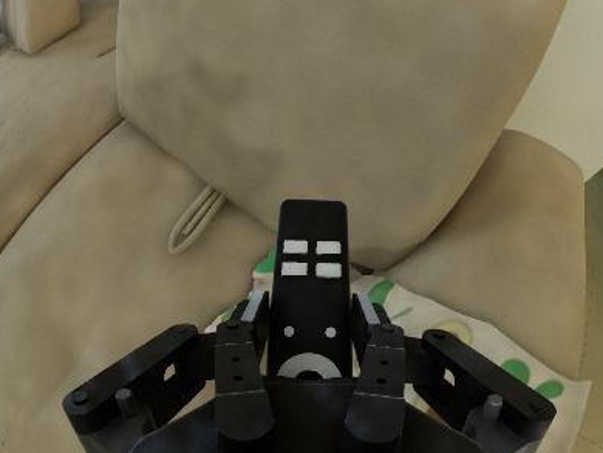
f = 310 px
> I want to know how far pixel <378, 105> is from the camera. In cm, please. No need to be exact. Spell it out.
twenty-six centimetres
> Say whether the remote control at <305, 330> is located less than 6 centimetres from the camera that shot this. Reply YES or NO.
NO
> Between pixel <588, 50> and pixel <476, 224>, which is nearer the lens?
pixel <476, 224>
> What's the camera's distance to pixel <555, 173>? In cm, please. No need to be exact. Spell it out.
thirty-two centimetres
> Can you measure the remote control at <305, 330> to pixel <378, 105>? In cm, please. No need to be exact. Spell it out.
twenty-one centimetres
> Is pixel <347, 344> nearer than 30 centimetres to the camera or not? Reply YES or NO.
YES
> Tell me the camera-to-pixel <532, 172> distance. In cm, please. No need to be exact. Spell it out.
thirty-two centimetres
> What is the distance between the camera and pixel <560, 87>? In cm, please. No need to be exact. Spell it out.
fifty-two centimetres
